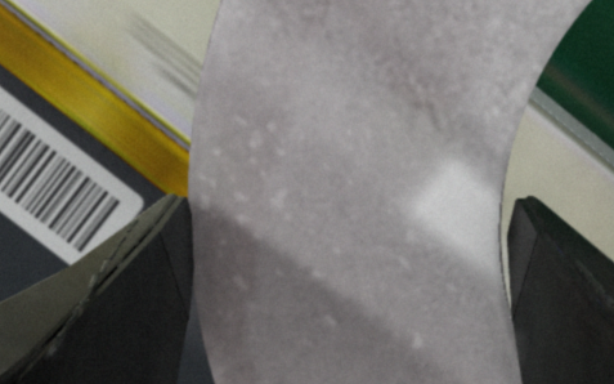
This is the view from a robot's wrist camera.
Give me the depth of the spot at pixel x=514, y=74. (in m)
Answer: About 0.144 meters
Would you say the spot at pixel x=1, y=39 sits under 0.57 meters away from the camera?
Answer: Yes
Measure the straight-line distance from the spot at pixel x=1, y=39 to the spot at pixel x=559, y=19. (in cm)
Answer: About 14.3 centimeters
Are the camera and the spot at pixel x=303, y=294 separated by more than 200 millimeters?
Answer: No
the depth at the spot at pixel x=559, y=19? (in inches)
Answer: About 5.6 inches
